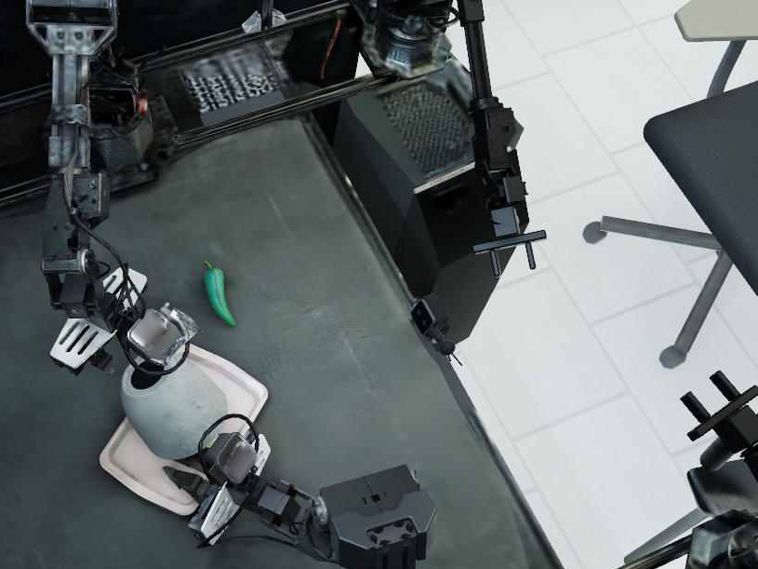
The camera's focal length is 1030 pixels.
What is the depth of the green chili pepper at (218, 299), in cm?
157.2
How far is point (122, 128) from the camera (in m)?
1.52
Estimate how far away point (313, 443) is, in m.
1.42
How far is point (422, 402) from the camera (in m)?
1.46
